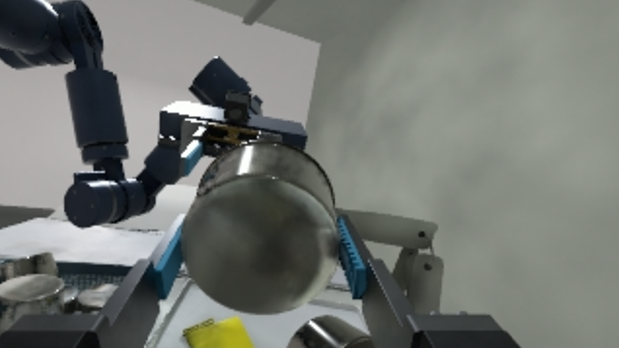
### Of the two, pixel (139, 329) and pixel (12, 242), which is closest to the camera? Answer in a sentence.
In this photo, of pixel (139, 329) and pixel (12, 242), the one closer to the camera is pixel (139, 329).

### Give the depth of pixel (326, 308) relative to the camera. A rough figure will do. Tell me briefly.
Pixel (326, 308) lies at roughly 74cm from the camera.

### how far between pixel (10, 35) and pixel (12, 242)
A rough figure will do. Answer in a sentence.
The direct distance between pixel (10, 35) and pixel (12, 242) works out to 51cm.

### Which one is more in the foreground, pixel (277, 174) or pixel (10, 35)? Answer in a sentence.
Measured from the camera, the closer of pixel (277, 174) and pixel (10, 35) is pixel (277, 174).

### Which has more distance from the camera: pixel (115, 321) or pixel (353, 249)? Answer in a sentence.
Of pixel (353, 249) and pixel (115, 321), the one farther from the camera is pixel (353, 249).

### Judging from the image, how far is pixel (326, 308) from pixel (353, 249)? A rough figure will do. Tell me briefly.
As the crow flies, pixel (326, 308) to pixel (353, 249) is 65cm.

